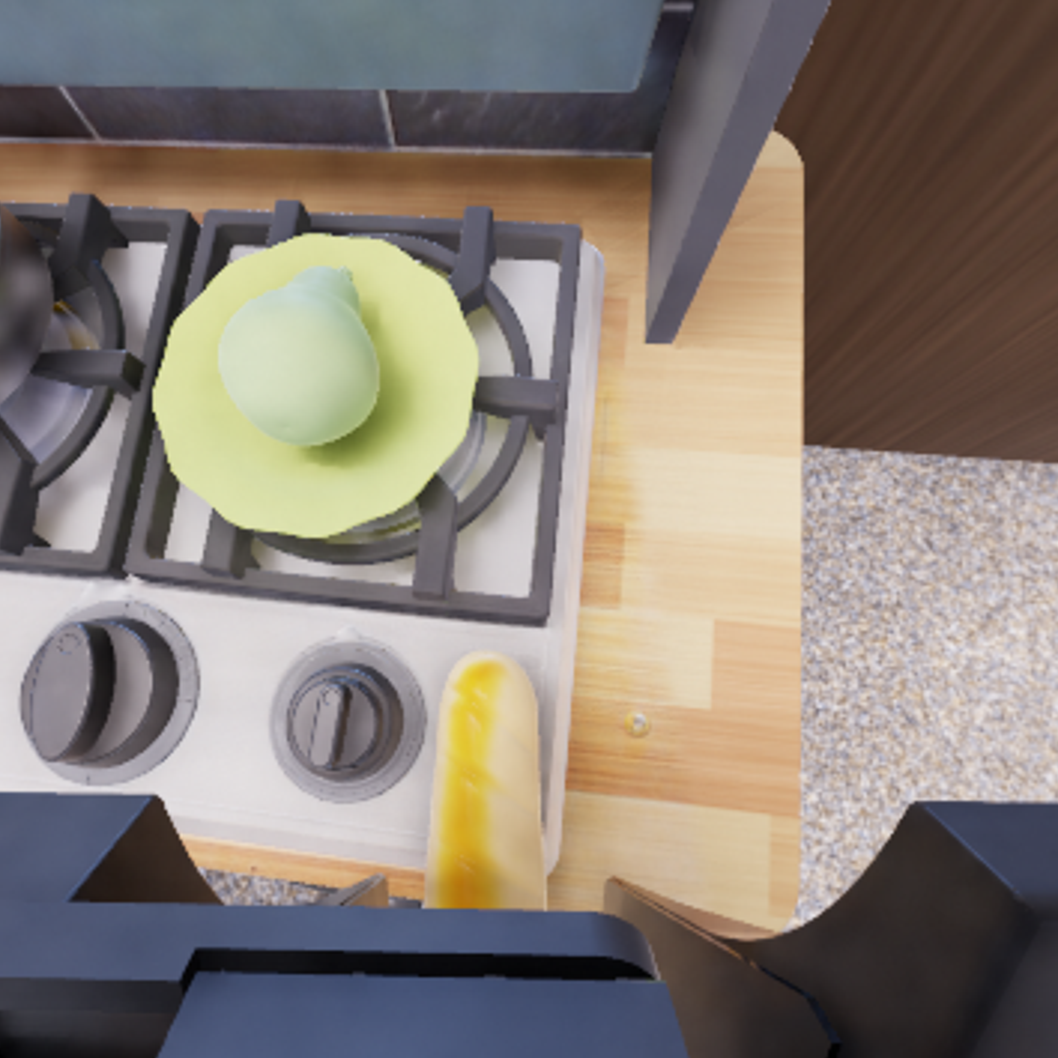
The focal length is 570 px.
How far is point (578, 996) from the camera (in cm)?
3.4
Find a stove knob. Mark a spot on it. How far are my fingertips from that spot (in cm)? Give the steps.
Where the fingertips would meet: at (495, 893), depth ~ 14.6 cm
Stove knob: at (94, 712), depth ~ 16.4 cm
Ahead = object depth - fingertip depth = 16.4 - 14.6 = 1.8 cm
Right of the fingertips ~ -11.5 cm
Down from the fingertips ~ -4.2 cm
Total distance = sqrt(ahead**2 + right**2 + down**2) = sqrt(1.8**2 + (-11.5)**2 + (-4.2)**2) = 12.4 cm
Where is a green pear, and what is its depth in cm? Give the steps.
Pixel: (270, 372)
Opposite edges: (224, 386), (369, 337)
Size in pixels = sqrt((369 - 224)**2 + (386 - 337)**2) = 153 px
Real size ~ 3.8 cm
Depth = focal length * real size / size in pixels = 570 * 3.8 / 153 = 14.2 cm
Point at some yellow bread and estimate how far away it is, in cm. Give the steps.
Pixel: (497, 745)
Opposite edges: (434, 780), (537, 780)
Size in pixels = 537 - 434 = 103 px
Real size ~ 2.8 cm
Depth = focal length * real size / size in pixels = 570 * 2.8 / 103 = 15.5 cm
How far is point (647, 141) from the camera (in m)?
0.214
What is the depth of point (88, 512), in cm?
19.6
